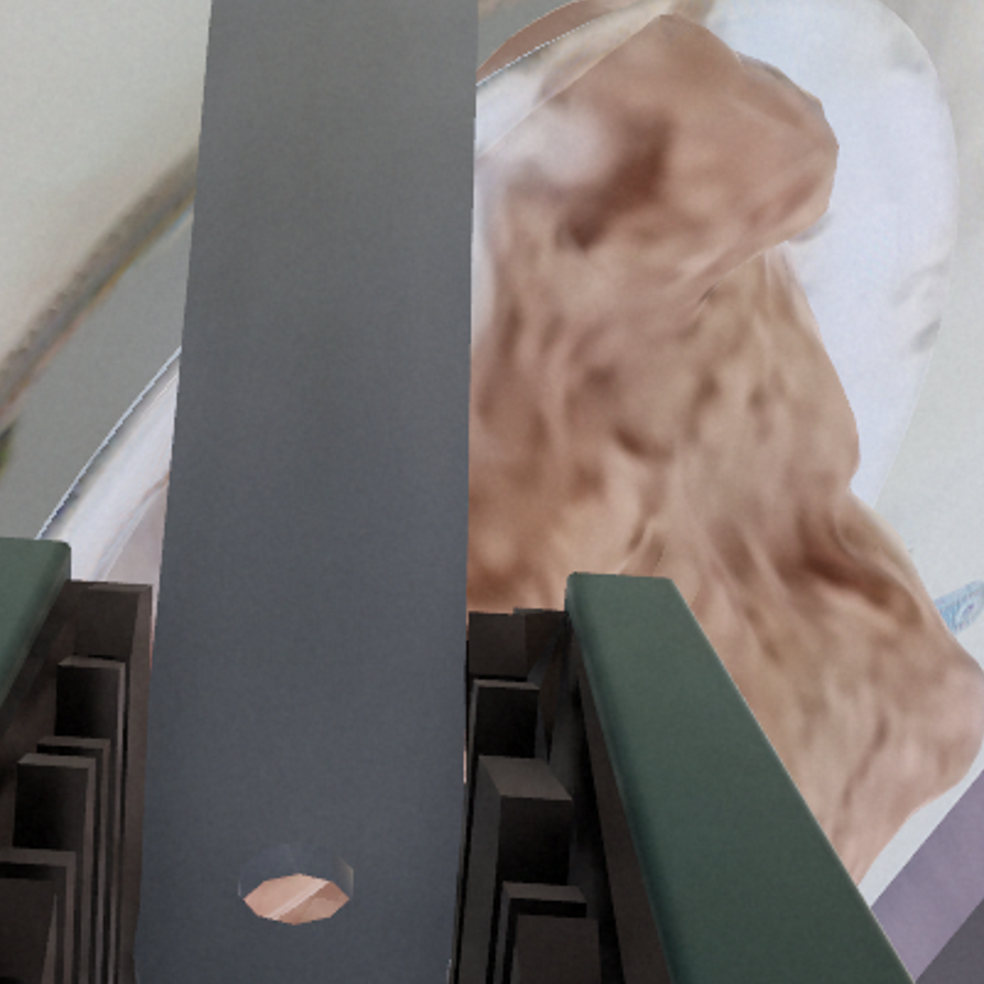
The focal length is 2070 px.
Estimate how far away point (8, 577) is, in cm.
7.4
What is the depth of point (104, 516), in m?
0.234
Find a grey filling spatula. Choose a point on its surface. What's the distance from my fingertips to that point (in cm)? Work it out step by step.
Where the fingertips would meet: at (300, 855), depth: about 8.2 cm
Grey filling spatula: at (288, 435), depth: about 11.2 cm
Forward = object depth - fingertip depth = 11.2 - 8.2 = 3.0 cm
Right of the fingertips: about 0.0 cm
Down from the fingertips: about -1.8 cm
Total distance = sqrt(forward^2 + right^2 + down^2) = sqrt(3.0^2 + 0.0^2 + (-1.8)^2) = 3.5 cm
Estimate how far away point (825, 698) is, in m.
0.282
